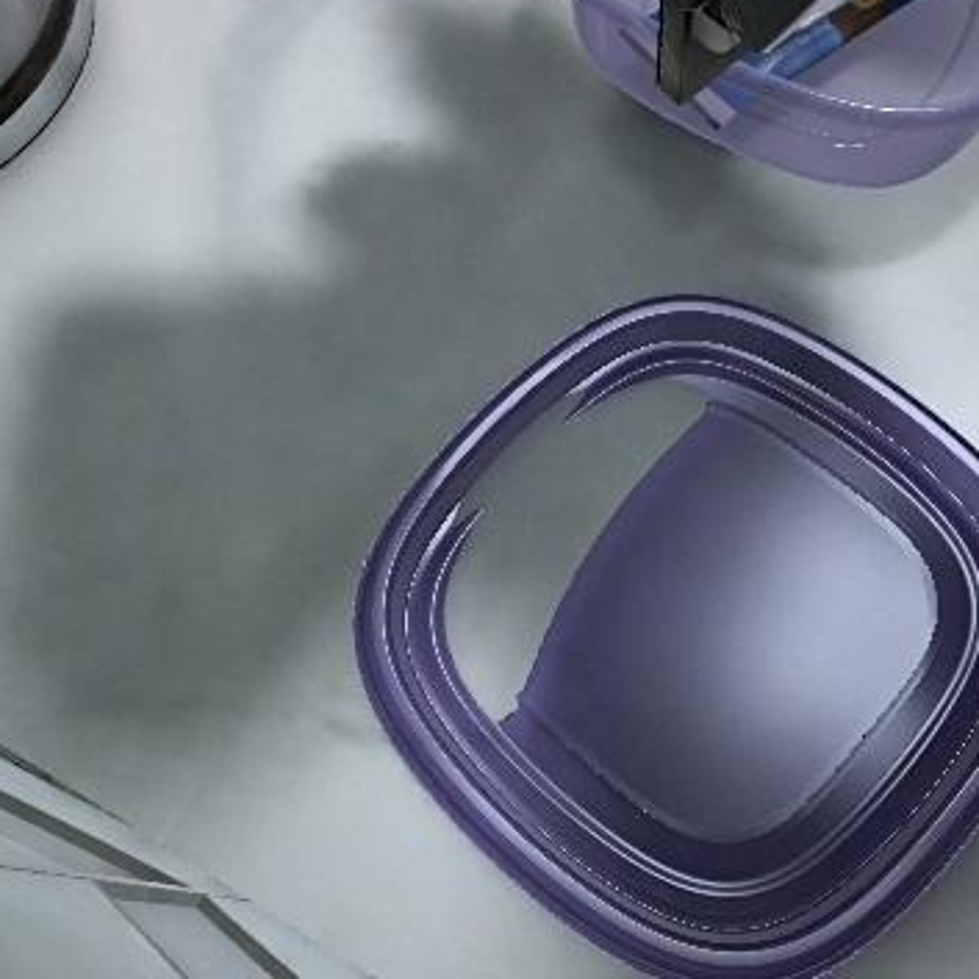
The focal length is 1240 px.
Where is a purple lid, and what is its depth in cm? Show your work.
Position in the image: (866, 658)
Edge pixels: (455, 433), (973, 836)
Span in pixels = sqrt((973 - 455)**2 + (836 - 433)**2) = 656 px
Physical span ~ 16.9 cm
Depth = focal length * physical span / span in pixels = 1240 * 16.9 / 656 = 31.9 cm
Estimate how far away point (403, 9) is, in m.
0.43
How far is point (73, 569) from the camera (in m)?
0.36
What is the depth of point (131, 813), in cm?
32.6
